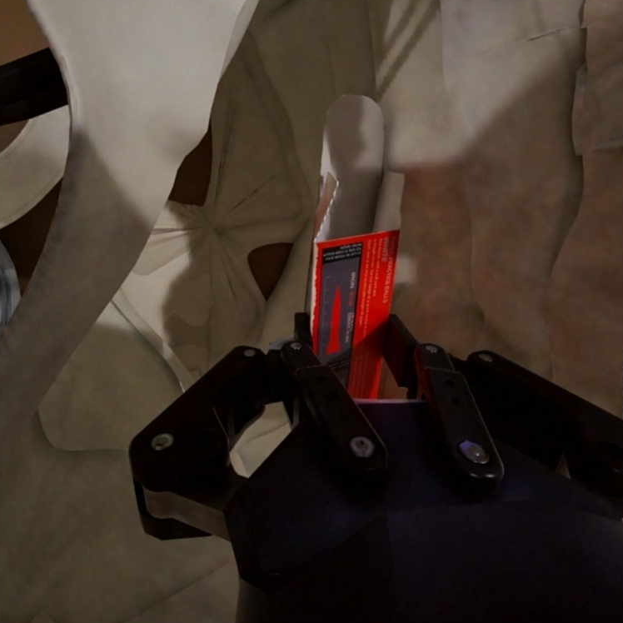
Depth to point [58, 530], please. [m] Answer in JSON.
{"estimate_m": 0.094}
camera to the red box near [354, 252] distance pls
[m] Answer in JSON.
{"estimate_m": 0.135}
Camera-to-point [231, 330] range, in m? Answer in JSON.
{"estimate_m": 0.343}
